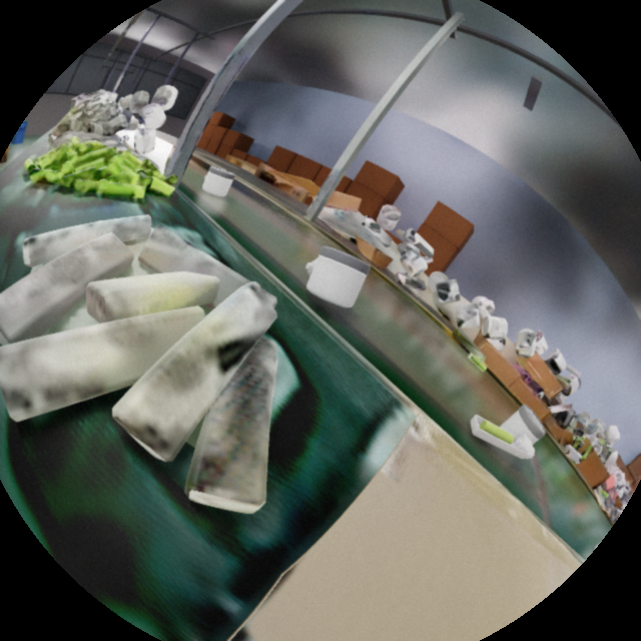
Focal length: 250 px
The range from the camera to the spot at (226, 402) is 9.5 cm.
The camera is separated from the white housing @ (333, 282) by 24.4 cm.
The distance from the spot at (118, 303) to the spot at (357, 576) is 15.3 cm.
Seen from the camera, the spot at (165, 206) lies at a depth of 25.1 cm.
